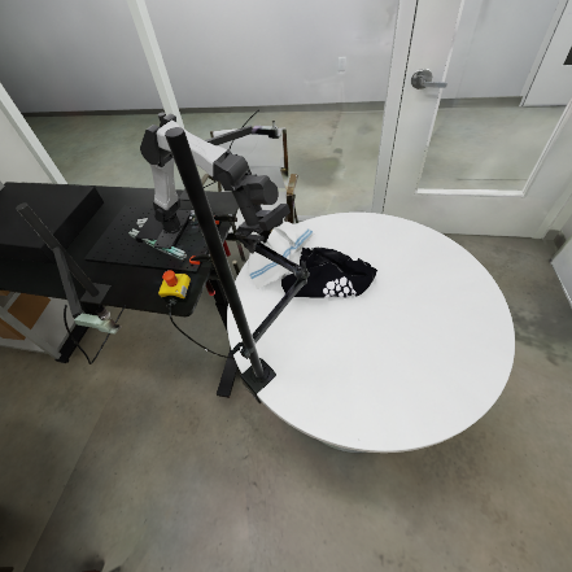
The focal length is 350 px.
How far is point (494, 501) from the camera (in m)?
1.318
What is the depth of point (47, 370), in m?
1.932
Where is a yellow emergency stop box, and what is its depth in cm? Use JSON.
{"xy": [186, 284], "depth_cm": 109.3}
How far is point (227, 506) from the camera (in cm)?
141.1
